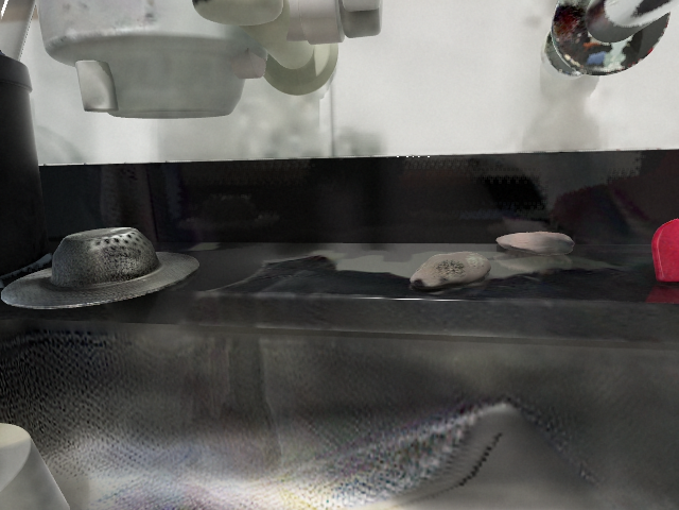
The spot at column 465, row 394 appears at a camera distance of 19 cm.
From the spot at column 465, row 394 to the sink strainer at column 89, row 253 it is 19 cm.
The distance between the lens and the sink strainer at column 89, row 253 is 20 cm.
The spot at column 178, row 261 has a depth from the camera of 24 cm.
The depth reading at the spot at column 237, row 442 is 22 cm.
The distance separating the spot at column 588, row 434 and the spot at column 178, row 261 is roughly 23 cm.
